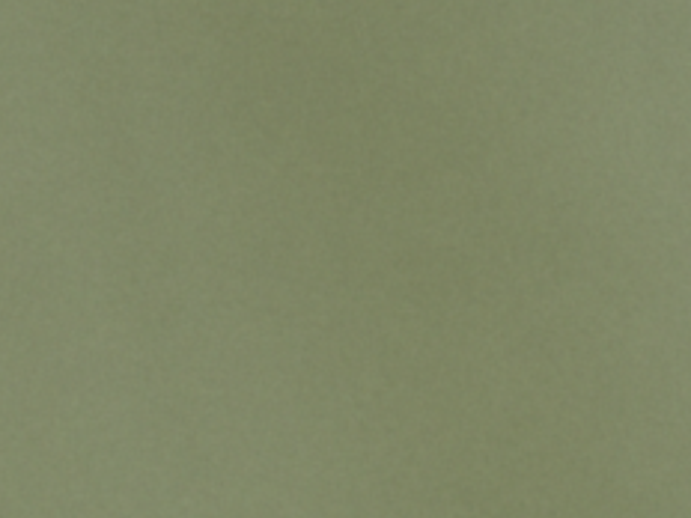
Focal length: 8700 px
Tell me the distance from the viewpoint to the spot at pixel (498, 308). 96.5 cm
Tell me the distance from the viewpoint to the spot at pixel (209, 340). 95.2 cm
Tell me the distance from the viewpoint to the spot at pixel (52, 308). 94.6 cm
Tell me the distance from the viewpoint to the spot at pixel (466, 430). 96.0 cm
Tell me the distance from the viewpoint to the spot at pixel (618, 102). 97.7 cm
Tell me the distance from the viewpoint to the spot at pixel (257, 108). 96.1 cm
